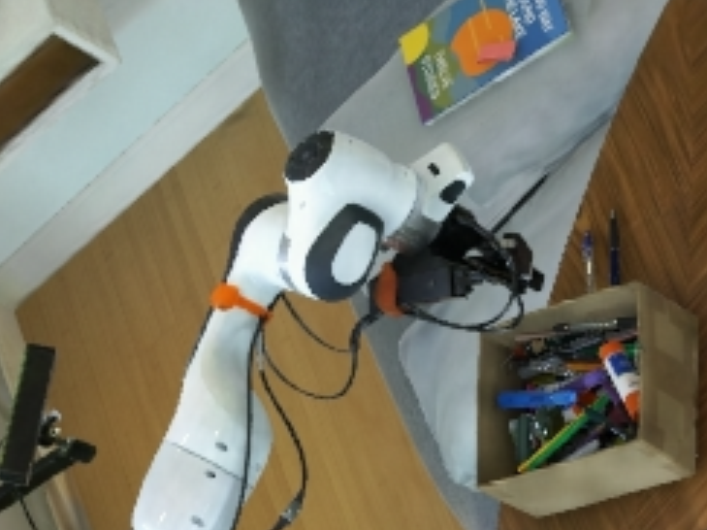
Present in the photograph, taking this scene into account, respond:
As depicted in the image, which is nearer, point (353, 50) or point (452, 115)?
point (452, 115)

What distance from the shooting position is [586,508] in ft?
14.60

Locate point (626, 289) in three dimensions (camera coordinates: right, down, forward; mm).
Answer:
(305, 28, 4389)

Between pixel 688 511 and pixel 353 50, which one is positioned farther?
pixel 353 50

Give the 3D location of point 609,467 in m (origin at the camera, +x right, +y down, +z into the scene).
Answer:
(0.283, 0.223, 4.347)

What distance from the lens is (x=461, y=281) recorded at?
4279mm

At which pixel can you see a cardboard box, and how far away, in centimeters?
[667, 391], 434.7 centimeters

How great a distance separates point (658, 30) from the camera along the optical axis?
4652mm

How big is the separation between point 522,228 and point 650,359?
0.78m

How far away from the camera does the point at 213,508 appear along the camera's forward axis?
13.865ft

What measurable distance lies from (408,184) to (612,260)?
34.8cm

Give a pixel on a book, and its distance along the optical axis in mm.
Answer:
(455,39), 5195 mm

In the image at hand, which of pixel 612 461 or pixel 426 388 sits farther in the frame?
pixel 426 388

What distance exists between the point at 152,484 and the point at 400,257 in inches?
15.12

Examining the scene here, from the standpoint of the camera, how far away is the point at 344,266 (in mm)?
4263

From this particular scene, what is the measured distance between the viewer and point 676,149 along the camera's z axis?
4562mm

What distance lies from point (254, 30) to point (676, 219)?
1592 millimetres

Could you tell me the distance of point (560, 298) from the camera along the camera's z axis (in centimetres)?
459.8

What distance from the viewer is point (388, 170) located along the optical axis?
4291mm
